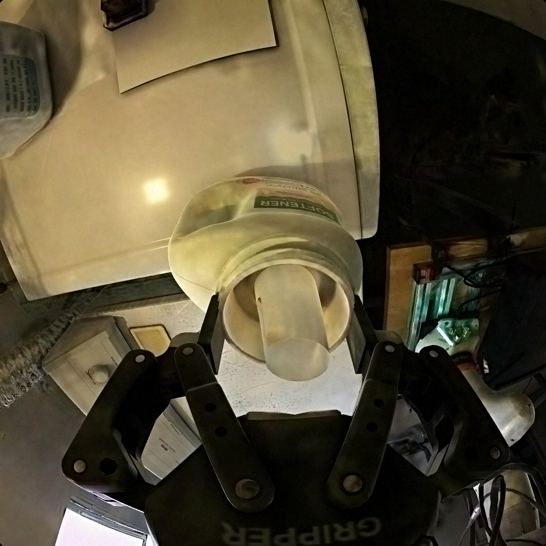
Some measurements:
measured depth of the spot at pixel x=495, y=462 ... 45 mm.
3D dist the spot at pixel x=413, y=17 to the spot at pixel x=338, y=327 ... 1683 mm.
nearer item, the white detergent container near x=277, y=234 vs the appliance near x=368, y=127 ... The white detergent container.
distance camera to the spot at pixel x=392, y=32 ... 852 mm.
distance camera to the spot at pixel x=64, y=144 ... 265 mm.
